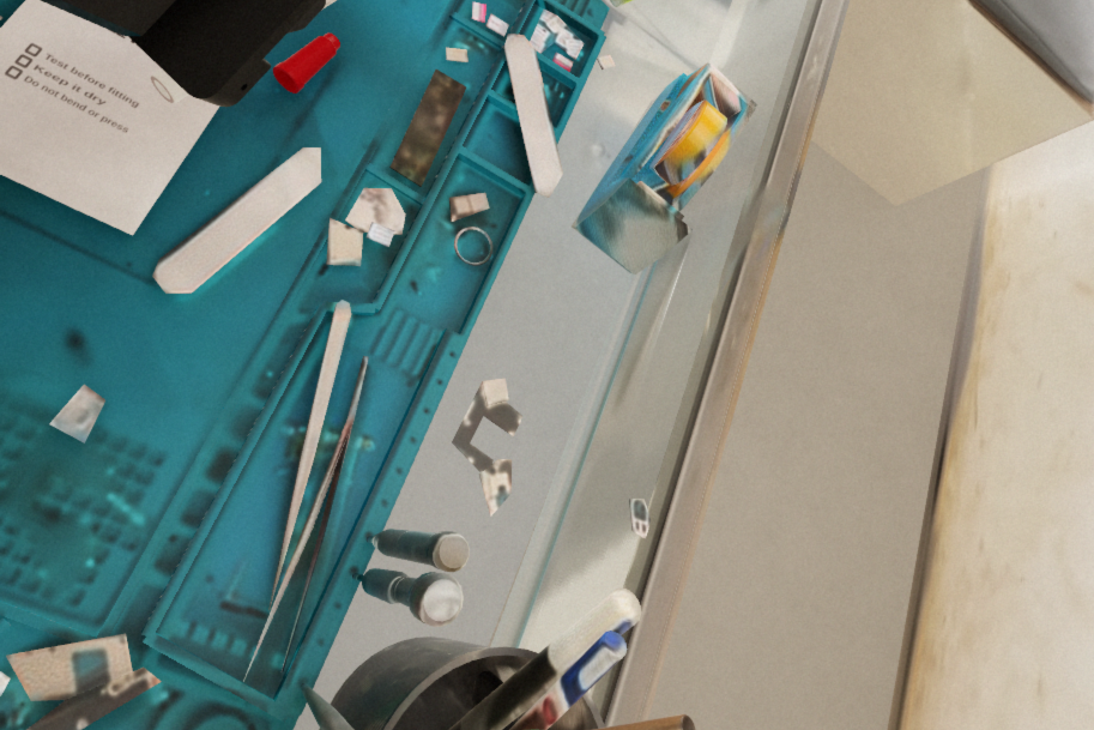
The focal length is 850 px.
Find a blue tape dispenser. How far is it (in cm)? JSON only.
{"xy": [682, 146], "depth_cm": 46.0}
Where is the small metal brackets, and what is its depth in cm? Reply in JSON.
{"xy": [496, 476], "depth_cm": 42.0}
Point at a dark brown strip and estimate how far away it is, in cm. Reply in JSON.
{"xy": [413, 154], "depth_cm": 44.7}
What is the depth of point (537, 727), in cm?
30.3
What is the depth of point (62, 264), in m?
0.360
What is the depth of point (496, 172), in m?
0.463
